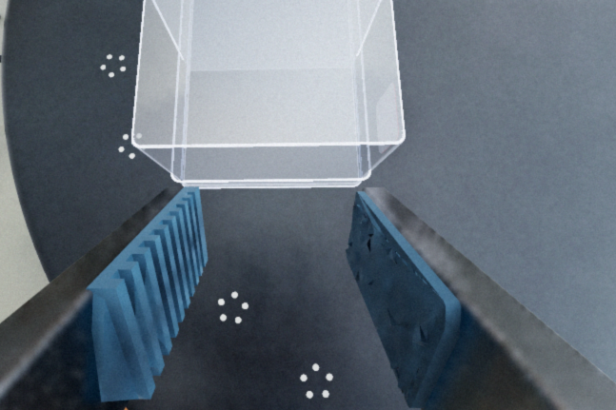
What's the offset between my fingertips and the spot at pixel column 490, row 117, per axis of my own frame? Report lengths in centimetres.
Right by 12.1 cm, up by 2.2 cm, forward by 9.0 cm
Before approaching the spot at pixel column 264, row 365, how far must I move horizontally and vertically to be lined up? Report lengths in centimetres.
Left by 0.5 cm, down by 8.8 cm
If you want to line up with the spot at pixel column 492, row 184, is it a left or a right move?
Right
How far is it, along the gripper's heading, from the fingertips to the spot at pixel column 264, row 365? Report lengths in centimetres.
Roughly 1.8 cm
What's the along-axis gap between the gripper tips and the spot at pixel column 492, row 184? Report lengths in centimetres.
Roughly 6.9 cm
